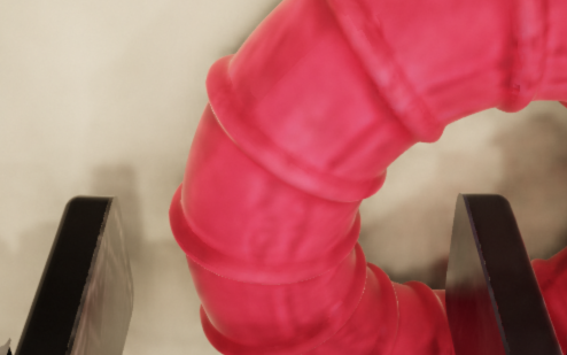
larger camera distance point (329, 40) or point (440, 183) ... point (440, 183)
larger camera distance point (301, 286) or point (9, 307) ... point (9, 307)
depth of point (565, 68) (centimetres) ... 9.3
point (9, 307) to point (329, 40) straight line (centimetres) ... 8.3
